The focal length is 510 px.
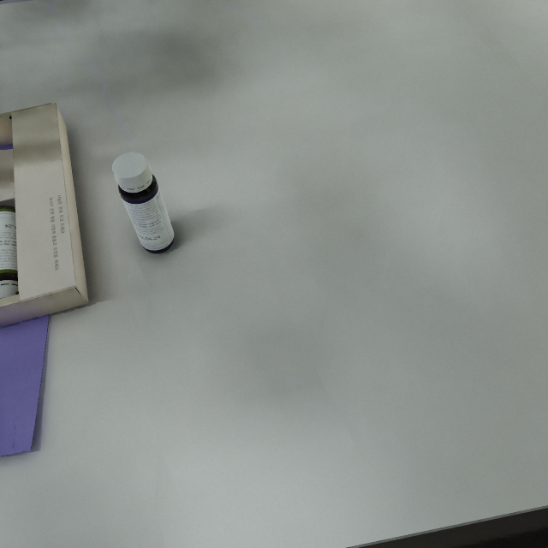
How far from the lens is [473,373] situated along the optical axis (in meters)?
0.308

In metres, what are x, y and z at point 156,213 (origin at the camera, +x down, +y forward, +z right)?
(-0.039, 0.327, -0.075)

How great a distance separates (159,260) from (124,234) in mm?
37

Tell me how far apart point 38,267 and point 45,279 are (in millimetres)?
11

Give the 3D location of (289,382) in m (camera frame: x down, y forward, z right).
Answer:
(0.065, 0.309, 0.010)

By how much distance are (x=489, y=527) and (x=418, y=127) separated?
12.15 inches

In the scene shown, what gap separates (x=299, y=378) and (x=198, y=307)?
0.270 ft

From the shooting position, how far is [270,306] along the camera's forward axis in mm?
337

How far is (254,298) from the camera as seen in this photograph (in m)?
0.340

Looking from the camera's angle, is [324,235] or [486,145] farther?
[486,145]

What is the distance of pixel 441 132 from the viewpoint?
16.47 inches

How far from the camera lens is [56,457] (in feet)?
0.949

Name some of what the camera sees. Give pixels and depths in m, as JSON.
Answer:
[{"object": "white bottle", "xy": [149, 227], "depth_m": 0.333}, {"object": "wooden tray", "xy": [41, 282], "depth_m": 0.318}]

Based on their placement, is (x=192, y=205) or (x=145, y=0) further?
(x=145, y=0)

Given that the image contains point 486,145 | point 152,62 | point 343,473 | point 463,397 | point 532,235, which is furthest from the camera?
point 152,62

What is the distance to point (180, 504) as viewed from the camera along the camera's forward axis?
10.79 inches

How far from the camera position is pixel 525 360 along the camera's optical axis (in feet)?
1.022

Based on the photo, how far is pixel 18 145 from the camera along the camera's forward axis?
1.257ft
